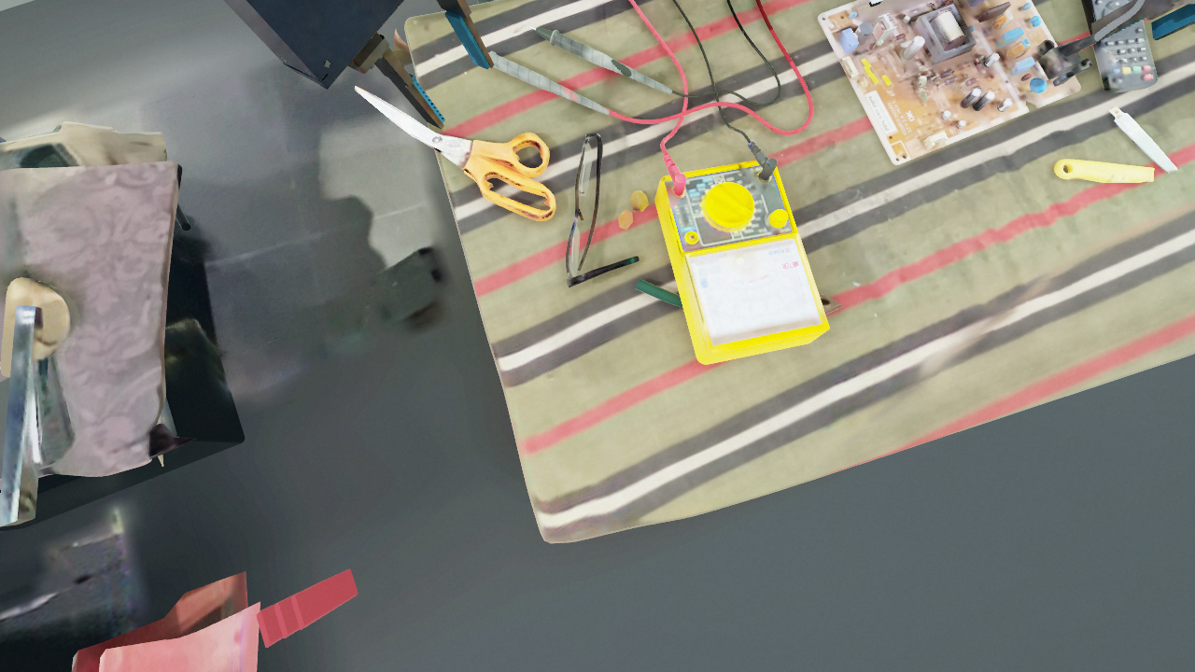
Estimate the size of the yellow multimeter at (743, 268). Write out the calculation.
Physical size ≈ 16.0 cm
Opposite edges: (716, 167), (765, 352)
Size in pixels = √((765 - 716)² + (352 - 167)²) = 191 px
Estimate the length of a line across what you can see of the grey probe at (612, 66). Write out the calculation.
Physical size ≈ 13.4 cm
Opposite edges: (531, 26), (661, 91)
Size in pixels = √((661 - 531)² + (91 - 26)²) = 145 px
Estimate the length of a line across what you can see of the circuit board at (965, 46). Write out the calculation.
Physical size ≈ 18.9 cm
Opposite edges: (855, 91), (1040, 16)
Size in pixels = √((1040 - 855)² + (91 - 16)²) = 200 px
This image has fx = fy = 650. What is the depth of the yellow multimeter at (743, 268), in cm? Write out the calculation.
Depth = focal length · physical size / size in pixels = 650 · 16.0 / 191 = 54.5 cm
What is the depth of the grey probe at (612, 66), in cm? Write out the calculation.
Depth = focal length · physical size / size in pixels = 650 · 13.4 / 145 = 60.1 cm
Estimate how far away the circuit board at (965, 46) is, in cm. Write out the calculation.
Depth = focal length · physical size / size in pixels = 650 · 18.9 / 200 = 61.4 cm
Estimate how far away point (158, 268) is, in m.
0.95
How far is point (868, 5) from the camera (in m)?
0.61
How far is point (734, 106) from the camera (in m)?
0.58
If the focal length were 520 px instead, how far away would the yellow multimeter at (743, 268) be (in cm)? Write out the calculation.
Depth = focal length · physical size / size in pixels = 520 · 16.0 / 191 = 43.6 cm
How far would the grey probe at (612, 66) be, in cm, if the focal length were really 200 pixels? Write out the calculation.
Depth = focal length · physical size / size in pixels = 200 · 13.4 / 145 = 18.5 cm
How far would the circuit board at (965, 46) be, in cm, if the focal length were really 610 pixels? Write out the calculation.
Depth = focal length · physical size / size in pixels = 610 · 18.9 / 200 = 57.6 cm
